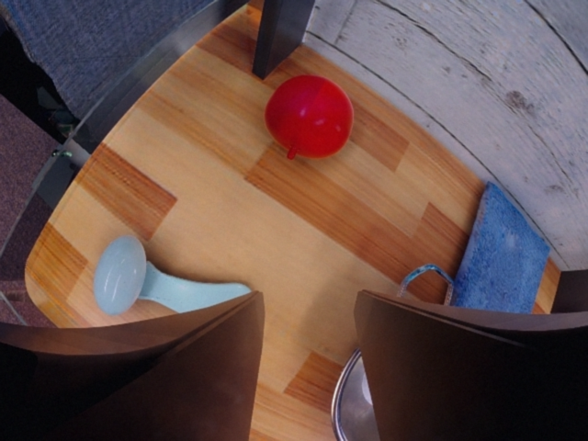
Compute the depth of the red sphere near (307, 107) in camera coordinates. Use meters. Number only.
0.122
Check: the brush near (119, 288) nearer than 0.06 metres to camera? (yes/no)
no
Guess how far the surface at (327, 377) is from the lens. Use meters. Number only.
0.147
